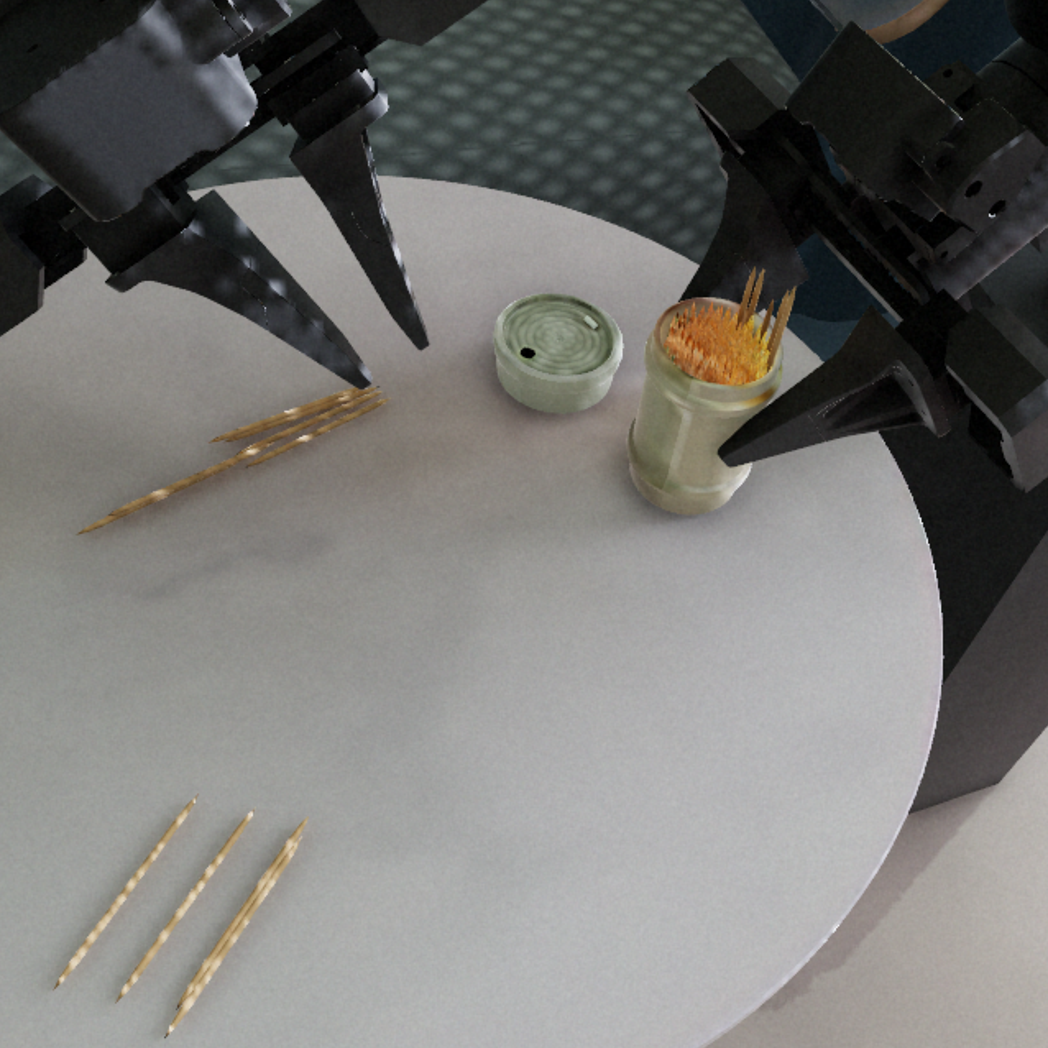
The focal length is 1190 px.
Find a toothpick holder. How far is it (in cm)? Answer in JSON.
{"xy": [690, 413], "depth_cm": 40.5}
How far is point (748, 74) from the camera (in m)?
0.428
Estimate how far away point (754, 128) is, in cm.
41.8
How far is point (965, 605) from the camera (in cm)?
64.0
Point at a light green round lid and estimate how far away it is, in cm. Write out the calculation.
Pixel: (557, 329)
Edge pixels: (496, 353), (622, 353)
Size in pixels = 622 - 496 = 126 px
Real size ≈ 4.9 cm
Depth = focal length * real size / size in pixels = 1190 * 4.9 / 126 = 46.3 cm
